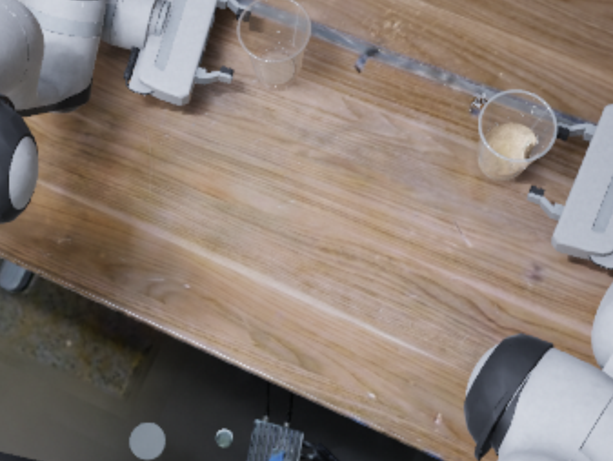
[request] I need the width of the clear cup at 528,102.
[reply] 0.3 ft
